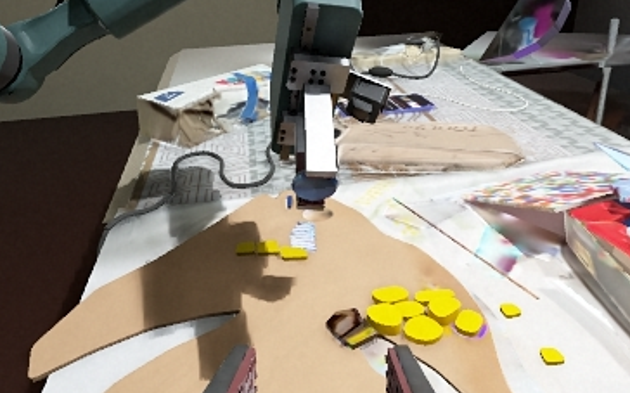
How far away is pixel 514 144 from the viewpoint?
67.4 centimetres

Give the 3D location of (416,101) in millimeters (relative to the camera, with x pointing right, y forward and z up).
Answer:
(180, 862, 170)

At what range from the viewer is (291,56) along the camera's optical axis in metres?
0.303

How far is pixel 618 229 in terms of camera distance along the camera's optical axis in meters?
0.402

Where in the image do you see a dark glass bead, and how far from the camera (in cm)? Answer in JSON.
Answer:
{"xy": [321, 186], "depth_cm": 30.0}

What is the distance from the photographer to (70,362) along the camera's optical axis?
37.9 cm

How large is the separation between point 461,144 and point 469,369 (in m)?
0.382

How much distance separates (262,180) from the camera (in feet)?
2.029

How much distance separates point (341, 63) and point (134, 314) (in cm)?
26.6

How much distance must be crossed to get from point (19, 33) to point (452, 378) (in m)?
0.428

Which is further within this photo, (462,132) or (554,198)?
(462,132)

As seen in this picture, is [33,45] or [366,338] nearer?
[366,338]

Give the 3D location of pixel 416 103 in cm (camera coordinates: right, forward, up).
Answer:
(17.8, 85.3, 16.5)

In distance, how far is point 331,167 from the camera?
0.287 metres

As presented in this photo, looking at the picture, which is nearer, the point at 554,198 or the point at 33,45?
the point at 33,45

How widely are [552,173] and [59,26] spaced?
54.2 centimetres

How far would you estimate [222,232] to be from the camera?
20.52 inches

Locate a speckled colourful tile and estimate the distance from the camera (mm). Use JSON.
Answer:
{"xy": [542, 194], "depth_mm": 496}

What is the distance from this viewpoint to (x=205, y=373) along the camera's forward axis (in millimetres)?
363
